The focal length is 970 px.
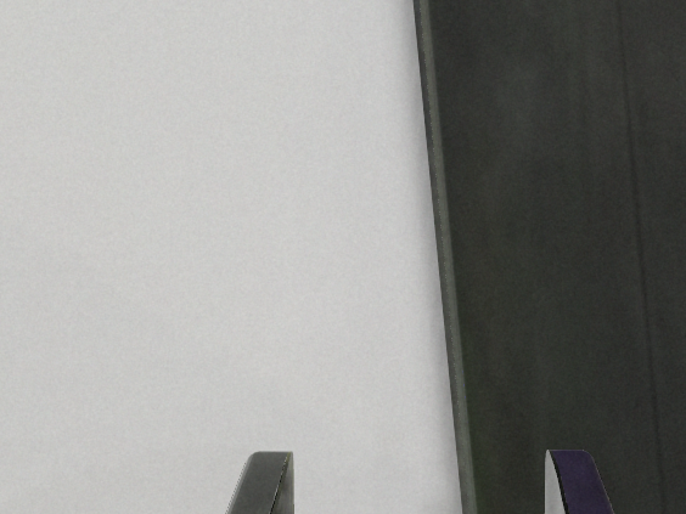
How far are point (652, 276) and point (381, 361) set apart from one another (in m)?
0.09

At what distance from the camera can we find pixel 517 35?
10.57 inches

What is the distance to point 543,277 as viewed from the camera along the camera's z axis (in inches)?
10.96

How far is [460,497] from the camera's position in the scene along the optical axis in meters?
0.29

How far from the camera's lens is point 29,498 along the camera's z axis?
0.25 metres

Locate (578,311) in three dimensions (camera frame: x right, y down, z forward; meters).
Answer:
(0.070, 0.016, 0.284)

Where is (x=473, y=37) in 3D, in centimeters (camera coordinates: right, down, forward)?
(3.7, -6.1, 26.3)

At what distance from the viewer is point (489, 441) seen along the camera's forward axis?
276mm

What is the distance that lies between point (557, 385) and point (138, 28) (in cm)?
15.4

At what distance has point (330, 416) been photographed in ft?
0.90

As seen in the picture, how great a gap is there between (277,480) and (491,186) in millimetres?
148

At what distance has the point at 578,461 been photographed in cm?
14.2

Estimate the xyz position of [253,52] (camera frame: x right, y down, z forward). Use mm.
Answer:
(-24, -55, 256)

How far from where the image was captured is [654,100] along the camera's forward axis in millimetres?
289

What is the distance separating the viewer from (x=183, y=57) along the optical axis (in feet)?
0.82

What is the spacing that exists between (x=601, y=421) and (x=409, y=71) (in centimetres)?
11.9
